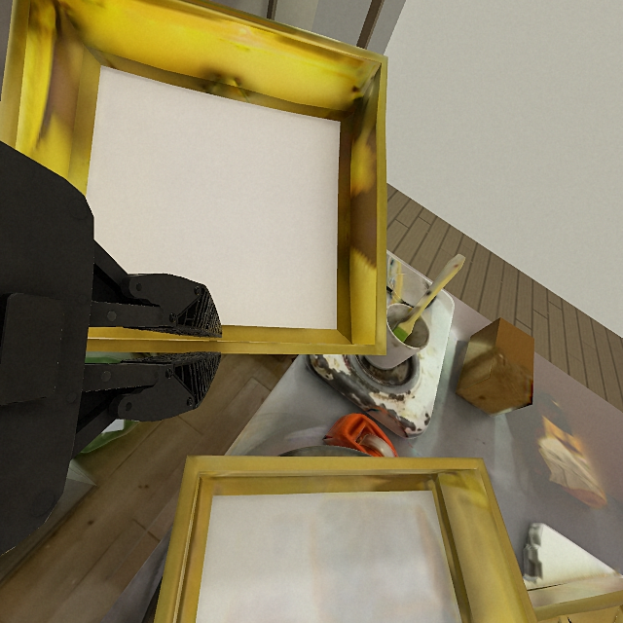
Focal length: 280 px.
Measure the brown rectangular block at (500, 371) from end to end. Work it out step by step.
Physical size: about 18.6 cm
Opposite edges: (489, 414), (513, 325)
Size in pixels = sqrt((513 - 489)^2 + (414 - 325)^2) = 92 px
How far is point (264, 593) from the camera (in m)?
0.210
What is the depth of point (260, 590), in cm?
21.0
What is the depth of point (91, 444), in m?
0.797
